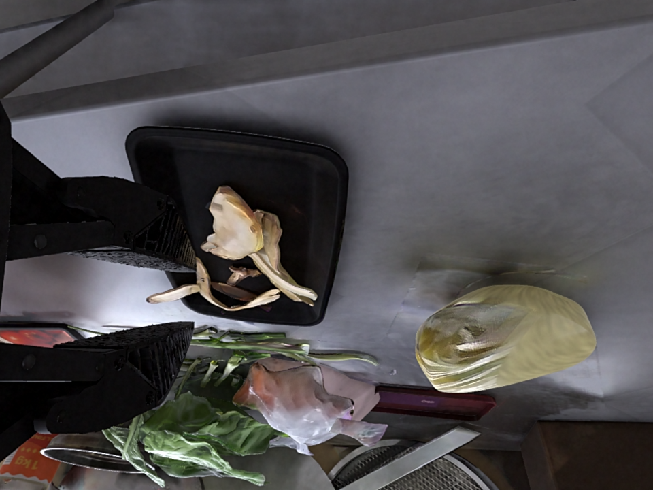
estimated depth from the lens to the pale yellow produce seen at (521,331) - 30.3 centimetres
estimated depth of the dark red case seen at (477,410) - 55.3 centimetres
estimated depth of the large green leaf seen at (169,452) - 48.3 centimetres
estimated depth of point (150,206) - 13.9 centimetres
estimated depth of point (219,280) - 35.2 centimetres
